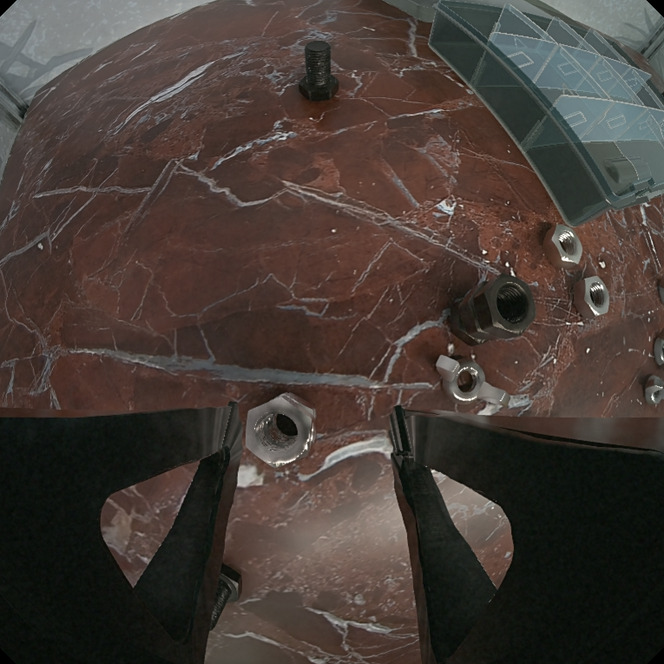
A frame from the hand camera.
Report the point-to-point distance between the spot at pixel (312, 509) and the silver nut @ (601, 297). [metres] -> 0.206 meters
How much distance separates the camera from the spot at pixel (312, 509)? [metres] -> 0.138 meters
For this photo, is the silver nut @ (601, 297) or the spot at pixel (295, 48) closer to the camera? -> The silver nut @ (601, 297)
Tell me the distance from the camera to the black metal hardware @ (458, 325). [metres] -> 0.137 meters
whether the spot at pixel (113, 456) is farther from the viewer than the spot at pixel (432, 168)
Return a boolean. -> False
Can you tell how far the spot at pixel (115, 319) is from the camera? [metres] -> 0.150 meters
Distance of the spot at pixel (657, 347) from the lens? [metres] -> 0.144 meters
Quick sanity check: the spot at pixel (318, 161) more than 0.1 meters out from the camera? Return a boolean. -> True
